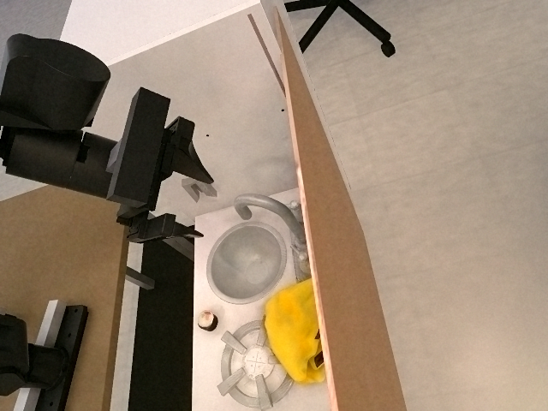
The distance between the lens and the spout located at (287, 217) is 23.1 inches.
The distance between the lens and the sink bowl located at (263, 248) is 30.4 inches.
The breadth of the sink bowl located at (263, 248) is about 6.4 inches.
